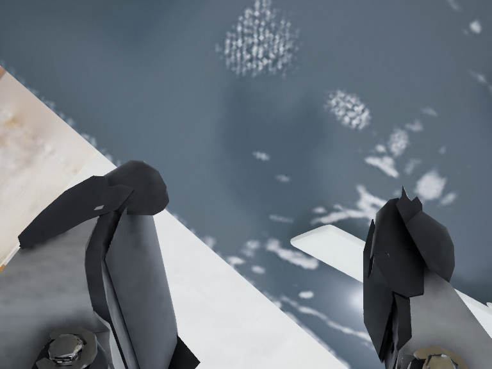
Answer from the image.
How far left or right should I steer the arm to line up with the squeegee at (x=328, y=245)? Use centimeters. -> Something like 3.4 cm right.
How far left or right should I steer the arm to line up with the spot at (x=348, y=261)? Use centimeters. -> Something like 4.6 cm right.
How far left or right should I steer the arm to line up with the spot at (x=310, y=232)? Use centimeters. -> Something like 2.5 cm right.
